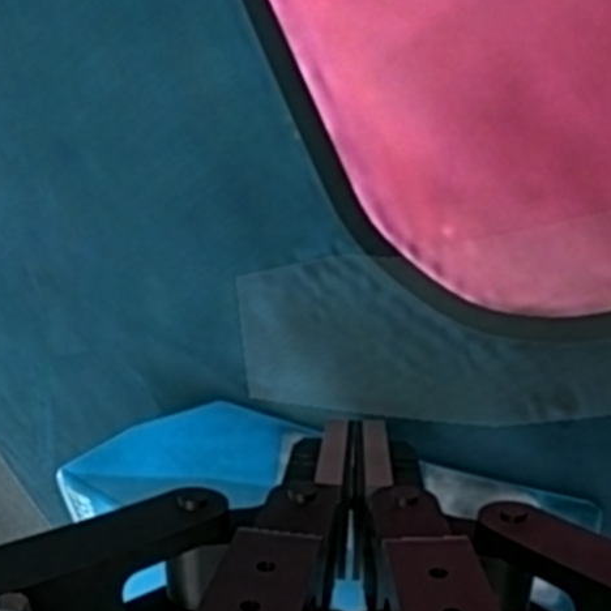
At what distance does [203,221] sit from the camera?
16.7cm

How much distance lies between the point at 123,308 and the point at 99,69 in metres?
0.077

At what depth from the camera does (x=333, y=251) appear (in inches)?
5.96

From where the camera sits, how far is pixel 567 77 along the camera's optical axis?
10.2cm

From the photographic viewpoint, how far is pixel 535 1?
0.322 ft

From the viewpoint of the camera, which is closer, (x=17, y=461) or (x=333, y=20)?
(x=333, y=20)

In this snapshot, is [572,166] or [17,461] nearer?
[572,166]

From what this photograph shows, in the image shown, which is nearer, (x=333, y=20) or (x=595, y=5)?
(x=595, y=5)

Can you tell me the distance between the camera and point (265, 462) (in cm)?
17.2

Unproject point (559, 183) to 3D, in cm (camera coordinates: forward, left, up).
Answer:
(11.3, -4.7, 2.2)

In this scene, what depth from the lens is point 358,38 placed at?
11.8cm

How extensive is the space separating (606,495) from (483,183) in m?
0.088

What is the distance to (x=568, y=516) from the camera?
0.484 ft

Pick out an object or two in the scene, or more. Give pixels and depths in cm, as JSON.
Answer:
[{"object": "blue cloth", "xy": [609, 349], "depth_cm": 12.5}]

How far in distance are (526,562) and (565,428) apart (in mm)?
60

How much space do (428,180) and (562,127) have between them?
0.097 feet

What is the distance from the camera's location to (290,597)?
74mm

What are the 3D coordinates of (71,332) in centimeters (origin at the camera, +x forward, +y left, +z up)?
(22.8, 8.6, -1.1)
